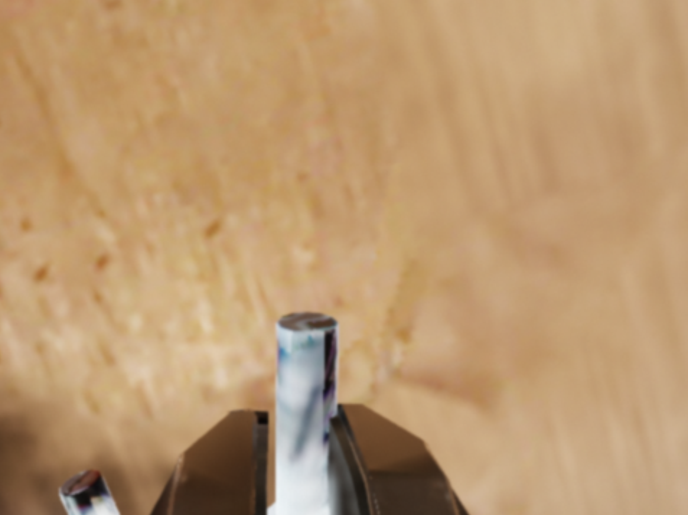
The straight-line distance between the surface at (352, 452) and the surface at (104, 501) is 6.8 centimetres.
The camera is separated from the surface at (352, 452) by 8.4 centimetres.
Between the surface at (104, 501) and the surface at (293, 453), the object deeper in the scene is the surface at (104, 501).
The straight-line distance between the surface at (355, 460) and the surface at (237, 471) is 1.2 centimetres.
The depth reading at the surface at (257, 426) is 9.8 centimetres.
